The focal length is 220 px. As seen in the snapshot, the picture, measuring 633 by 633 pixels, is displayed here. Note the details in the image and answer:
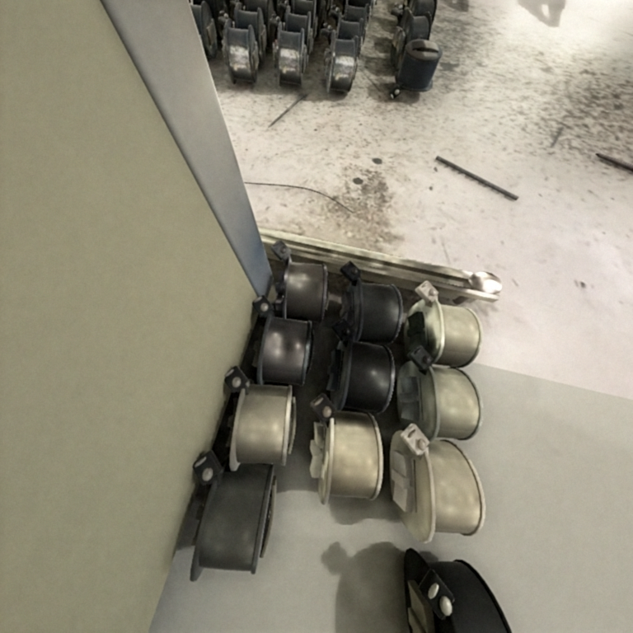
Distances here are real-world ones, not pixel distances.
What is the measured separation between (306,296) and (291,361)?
3.0 centimetres

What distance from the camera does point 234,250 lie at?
0.227ft

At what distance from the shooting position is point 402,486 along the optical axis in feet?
0.275

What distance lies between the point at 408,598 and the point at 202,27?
40.0cm

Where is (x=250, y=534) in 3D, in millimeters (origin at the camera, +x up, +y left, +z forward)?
(-71, 21, 71)

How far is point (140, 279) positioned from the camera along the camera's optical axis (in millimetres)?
39

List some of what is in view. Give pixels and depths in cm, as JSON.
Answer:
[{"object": "coil", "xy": [351, 466], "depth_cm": 7.8}]

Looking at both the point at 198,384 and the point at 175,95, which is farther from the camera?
the point at 198,384

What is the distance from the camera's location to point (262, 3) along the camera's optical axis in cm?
19.5

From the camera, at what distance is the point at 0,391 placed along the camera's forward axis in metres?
0.024

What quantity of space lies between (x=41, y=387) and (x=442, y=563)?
0.133 metres

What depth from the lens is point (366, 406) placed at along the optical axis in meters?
0.092

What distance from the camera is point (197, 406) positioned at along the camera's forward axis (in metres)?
0.070

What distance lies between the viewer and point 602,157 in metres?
0.184

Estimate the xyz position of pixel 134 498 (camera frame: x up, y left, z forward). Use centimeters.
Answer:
(-4.2, 4.2, 5.1)

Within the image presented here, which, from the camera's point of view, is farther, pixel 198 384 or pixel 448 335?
pixel 448 335

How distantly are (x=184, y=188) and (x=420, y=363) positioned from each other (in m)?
0.096

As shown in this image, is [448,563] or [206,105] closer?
[206,105]
